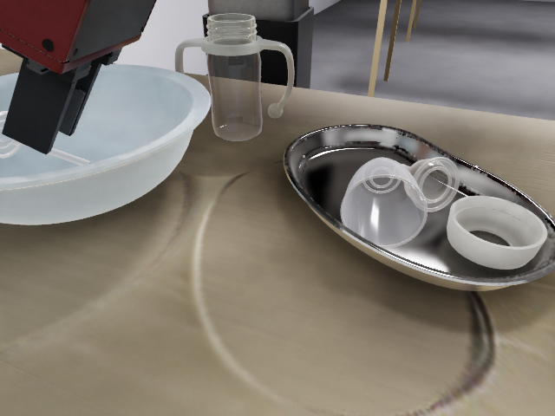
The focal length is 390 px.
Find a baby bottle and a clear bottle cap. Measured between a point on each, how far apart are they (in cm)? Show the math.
Baby bottle: pixel (238, 118), depth ≈ 34.3 cm
Clear bottle cap: pixel (389, 218), depth ≈ 25.7 cm
Offset across the image ≈ 13.7 cm
Depth offset = 34.3 - 25.7 = 8.6 cm
Distance = √(offset across the image² + depth offset²) = √(13.7² + 8.6²) = 16.2 cm
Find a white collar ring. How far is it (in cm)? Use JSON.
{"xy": [492, 211], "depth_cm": 24.8}
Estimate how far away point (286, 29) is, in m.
0.623
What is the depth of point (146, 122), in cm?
33.9
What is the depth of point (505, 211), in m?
0.244
